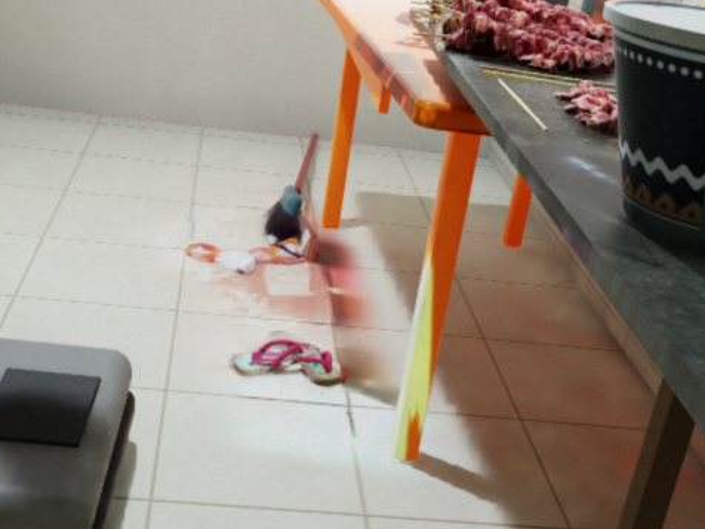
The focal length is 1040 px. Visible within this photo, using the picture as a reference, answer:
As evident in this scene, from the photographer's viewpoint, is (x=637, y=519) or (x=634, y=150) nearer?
(x=634, y=150)

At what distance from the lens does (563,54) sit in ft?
4.872

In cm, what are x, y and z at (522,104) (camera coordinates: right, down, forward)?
(20.3, -19.2, 126.3)

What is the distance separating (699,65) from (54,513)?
99.2 cm

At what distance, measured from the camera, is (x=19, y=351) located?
1.704 m

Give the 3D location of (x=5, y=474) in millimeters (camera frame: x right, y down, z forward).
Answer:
(-470, 284, 1393)

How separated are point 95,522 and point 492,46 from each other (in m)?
0.889

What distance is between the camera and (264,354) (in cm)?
219.3

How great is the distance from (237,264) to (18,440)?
3.932ft

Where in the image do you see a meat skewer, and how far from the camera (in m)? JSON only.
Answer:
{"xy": [542, 42], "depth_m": 1.487}

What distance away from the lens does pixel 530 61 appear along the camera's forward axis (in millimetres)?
1489

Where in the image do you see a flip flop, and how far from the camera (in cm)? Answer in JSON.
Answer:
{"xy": [268, 360], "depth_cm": 217.2}

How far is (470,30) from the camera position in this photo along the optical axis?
1516 mm

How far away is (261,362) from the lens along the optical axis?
216.4 centimetres

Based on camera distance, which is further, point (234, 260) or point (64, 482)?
point (234, 260)

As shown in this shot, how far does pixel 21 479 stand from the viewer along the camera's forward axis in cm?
139.0

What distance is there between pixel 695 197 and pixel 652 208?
0.039 metres

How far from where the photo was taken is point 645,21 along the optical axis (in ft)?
2.621

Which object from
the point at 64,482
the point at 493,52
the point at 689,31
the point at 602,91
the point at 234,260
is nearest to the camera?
the point at 689,31
